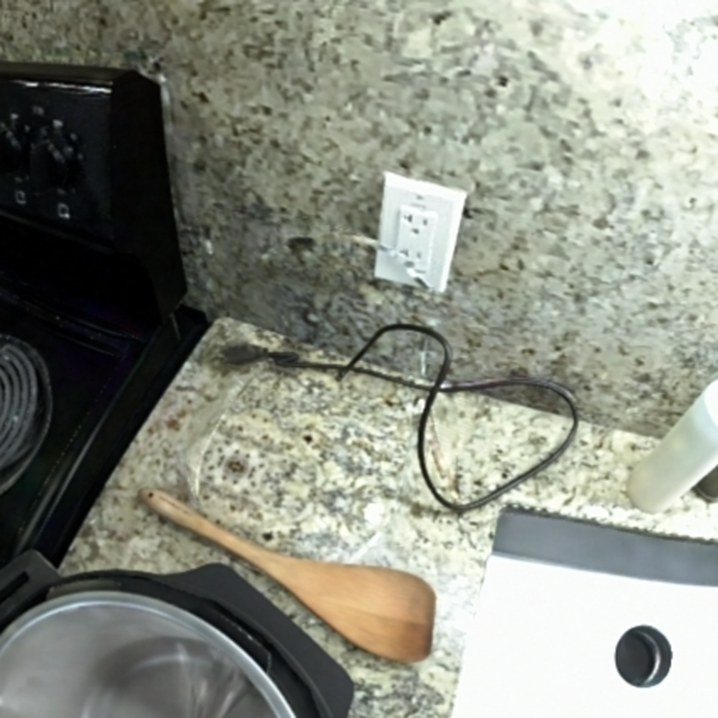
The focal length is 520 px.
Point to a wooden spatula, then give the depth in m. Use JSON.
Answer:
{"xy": [385, 616], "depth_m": 0.434}

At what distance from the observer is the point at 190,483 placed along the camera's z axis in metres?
0.519

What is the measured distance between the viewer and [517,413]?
0.583 metres

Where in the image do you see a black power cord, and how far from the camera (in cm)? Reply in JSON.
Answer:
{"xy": [254, 354], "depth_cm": 60.2}

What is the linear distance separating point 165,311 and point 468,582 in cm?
41.9

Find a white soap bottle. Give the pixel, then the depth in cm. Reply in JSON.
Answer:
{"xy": [653, 490], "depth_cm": 46.6}

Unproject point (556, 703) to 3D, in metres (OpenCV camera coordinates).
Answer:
(0.213, 0.427, 0.505)

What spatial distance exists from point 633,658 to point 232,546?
0.562m

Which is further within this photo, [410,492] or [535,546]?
[535,546]

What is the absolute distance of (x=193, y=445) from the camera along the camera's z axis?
21.50 inches

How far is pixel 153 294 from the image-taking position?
52.1cm

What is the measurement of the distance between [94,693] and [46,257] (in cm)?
48.1

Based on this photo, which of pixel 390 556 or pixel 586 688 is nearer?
pixel 390 556

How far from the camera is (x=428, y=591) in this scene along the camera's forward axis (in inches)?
17.27

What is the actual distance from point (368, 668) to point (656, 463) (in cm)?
34.0

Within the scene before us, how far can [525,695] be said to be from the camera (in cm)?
51.4

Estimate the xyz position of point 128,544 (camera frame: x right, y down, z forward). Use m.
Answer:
(-0.235, 0.189, 0.473)

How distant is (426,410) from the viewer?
1.421ft

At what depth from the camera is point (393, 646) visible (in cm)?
41.2

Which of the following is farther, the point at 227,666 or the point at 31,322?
the point at 31,322
